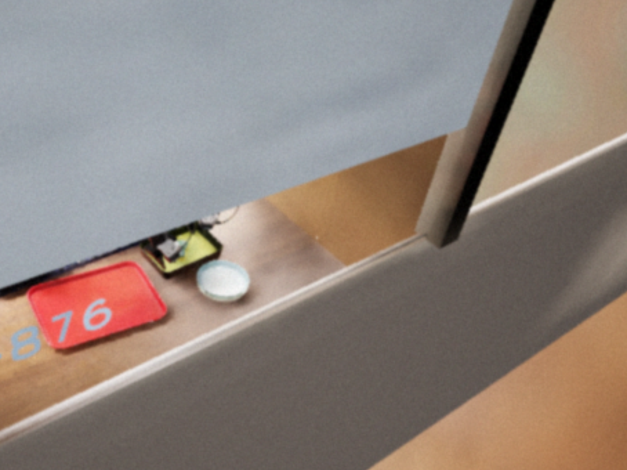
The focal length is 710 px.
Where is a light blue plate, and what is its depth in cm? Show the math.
Pixel: (225, 277)
Opposite edges: (197, 278), (248, 278)
Apparent size = 248 − 197 = 51 px
Real size ≈ 17.8 cm
Depth = focal length × real size / apparent size = 710 × 17.8 / 51 = 247.8 cm
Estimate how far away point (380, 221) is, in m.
2.43
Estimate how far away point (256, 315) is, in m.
1.86
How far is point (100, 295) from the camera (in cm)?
240.4
